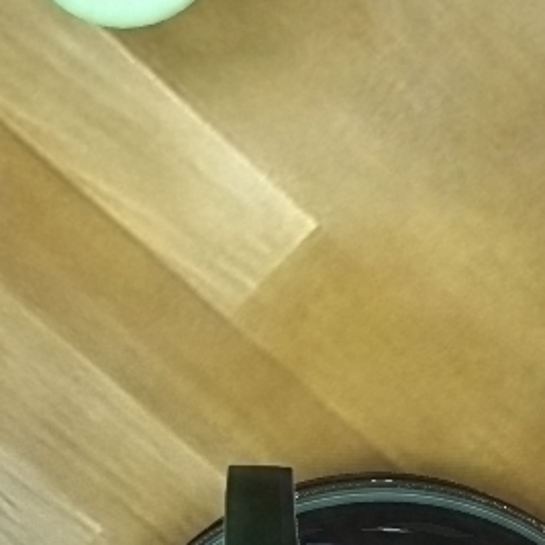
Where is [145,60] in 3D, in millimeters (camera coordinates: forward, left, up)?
(305, 24, 41)

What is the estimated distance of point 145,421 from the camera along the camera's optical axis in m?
0.330

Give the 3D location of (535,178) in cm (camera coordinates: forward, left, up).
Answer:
(31.4, -5.2, 1.8)

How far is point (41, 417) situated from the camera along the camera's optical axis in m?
0.329

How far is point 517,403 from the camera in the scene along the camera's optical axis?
329 mm

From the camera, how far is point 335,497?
32.0 centimetres

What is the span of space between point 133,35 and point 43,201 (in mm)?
38

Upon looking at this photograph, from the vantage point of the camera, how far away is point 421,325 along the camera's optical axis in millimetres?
323

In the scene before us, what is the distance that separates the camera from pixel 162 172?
31.2 cm

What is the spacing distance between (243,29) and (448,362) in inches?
3.16

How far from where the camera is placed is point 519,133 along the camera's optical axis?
31.1 centimetres

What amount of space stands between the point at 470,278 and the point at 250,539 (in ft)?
0.593

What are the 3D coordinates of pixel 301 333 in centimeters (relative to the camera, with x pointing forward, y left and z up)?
(32.4, -0.6, -1.3)

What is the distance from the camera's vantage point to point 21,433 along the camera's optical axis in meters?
0.330

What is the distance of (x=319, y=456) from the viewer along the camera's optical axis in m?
0.333
